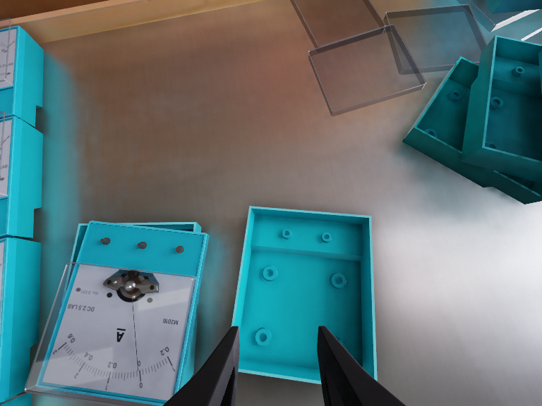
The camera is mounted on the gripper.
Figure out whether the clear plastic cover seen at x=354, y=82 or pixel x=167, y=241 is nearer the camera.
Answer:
Pixel x=167, y=241.
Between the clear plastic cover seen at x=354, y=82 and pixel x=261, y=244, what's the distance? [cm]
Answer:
18.3 centimetres.
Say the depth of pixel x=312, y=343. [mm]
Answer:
180 millimetres.
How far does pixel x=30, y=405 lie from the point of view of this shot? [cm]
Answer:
18.3 centimetres.
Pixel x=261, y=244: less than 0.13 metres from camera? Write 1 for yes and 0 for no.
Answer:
0
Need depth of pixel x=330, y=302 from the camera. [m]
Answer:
0.189 metres.
